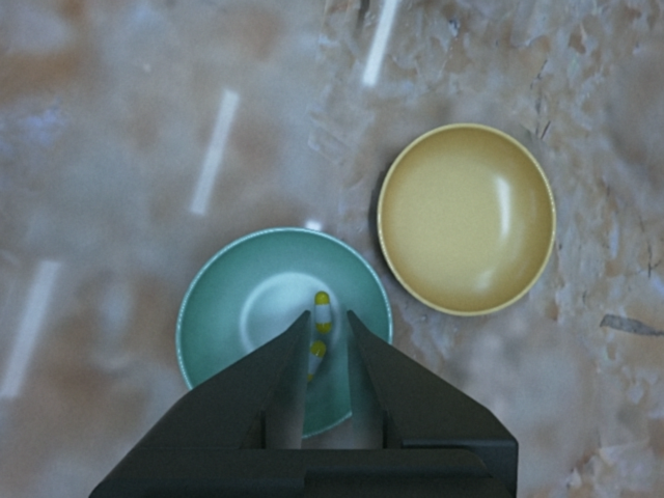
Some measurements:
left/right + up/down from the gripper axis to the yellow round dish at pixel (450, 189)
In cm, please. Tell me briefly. It's 7.0 centimeters right and 6.8 centimeters up.
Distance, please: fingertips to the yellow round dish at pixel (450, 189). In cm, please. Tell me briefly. I estimate 10.1 centimeters.
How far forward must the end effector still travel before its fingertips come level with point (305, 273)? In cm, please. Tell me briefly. 1.5 centimeters or so.
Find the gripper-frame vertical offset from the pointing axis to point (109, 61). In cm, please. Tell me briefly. Go 12.8 centimeters up.
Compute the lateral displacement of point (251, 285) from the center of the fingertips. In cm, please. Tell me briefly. Close to 4.0 centimeters left.
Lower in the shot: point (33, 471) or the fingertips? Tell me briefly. Point (33, 471) is lower in the shot.
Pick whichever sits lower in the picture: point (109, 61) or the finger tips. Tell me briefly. In the picture, the finger tips appear lower than point (109, 61).
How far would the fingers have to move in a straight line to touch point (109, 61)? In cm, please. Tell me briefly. Distance is 16.9 centimeters.
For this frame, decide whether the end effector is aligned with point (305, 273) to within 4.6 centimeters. yes
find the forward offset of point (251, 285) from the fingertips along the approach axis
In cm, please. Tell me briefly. It's 1.1 centimeters.
